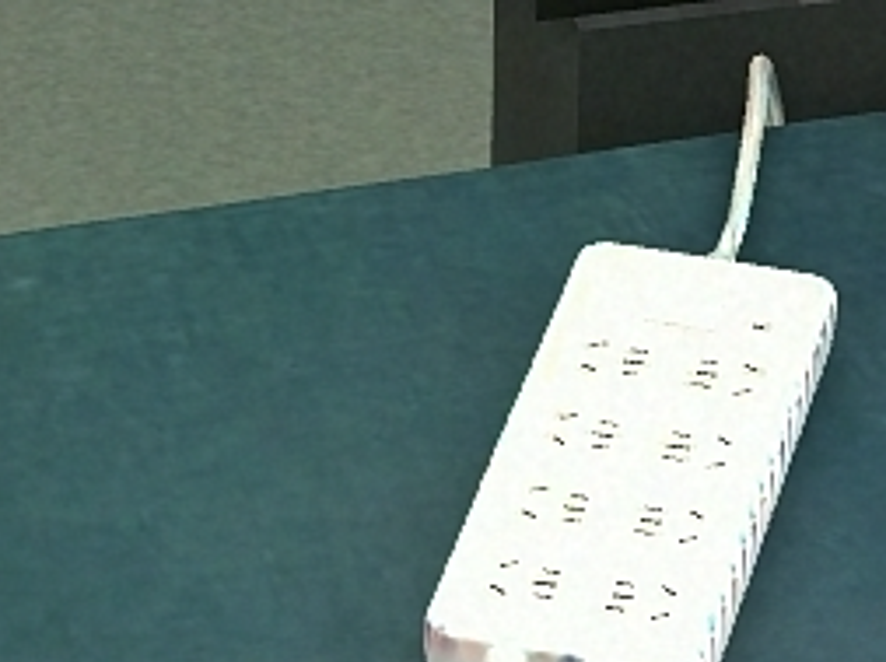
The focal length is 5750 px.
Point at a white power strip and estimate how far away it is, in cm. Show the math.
Position in the image: (632, 471)
Opposite edges: (501, 438), (762, 533)
Span in pixels = √((762 − 501)² + (533 − 438)²) = 278 px
Real span ≈ 9.9 cm
Depth = focal length × real span / span in pixels = 5750 × 9.9 / 278 = 204.8 cm
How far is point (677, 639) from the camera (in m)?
1.881
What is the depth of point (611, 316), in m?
2.023
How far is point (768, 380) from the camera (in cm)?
199.5
